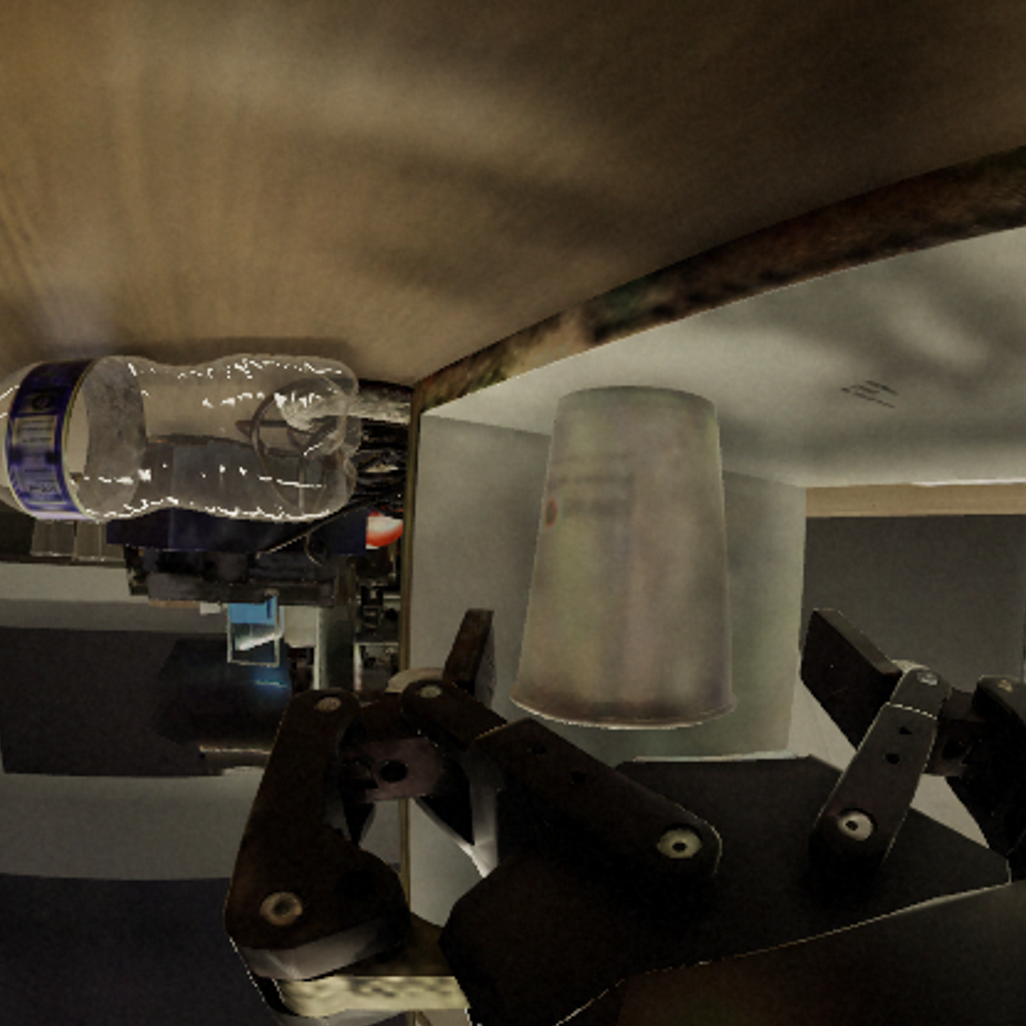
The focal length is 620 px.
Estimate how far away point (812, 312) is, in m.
0.121
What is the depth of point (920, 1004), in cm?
2.9
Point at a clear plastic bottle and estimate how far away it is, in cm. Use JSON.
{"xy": [275, 419], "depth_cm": 19.2}
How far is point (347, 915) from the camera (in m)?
0.064
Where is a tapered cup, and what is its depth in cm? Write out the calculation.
Position in the image: (611, 559)
Endpoints: (623, 385), (623, 729)
Span in the image = 729 - 385 = 344 px
Physical span ≈ 10.9 cm
Distance = focal length × physical span / span in the image = 620 × 10.9 / 344 = 19.6 cm
